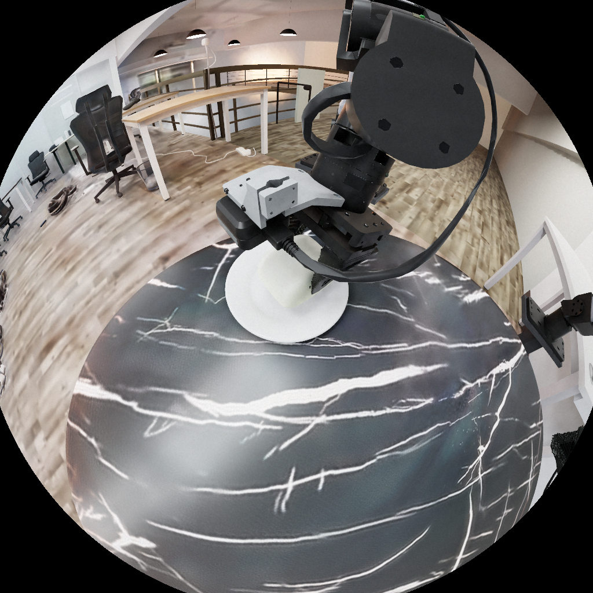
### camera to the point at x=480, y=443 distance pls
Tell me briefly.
I'd say 174 millimeters.

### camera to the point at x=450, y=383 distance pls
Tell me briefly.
I'd say 222 millimeters.

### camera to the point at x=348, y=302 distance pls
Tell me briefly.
I'd say 275 millimeters.

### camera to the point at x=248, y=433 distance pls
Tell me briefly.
I'd say 190 millimeters.

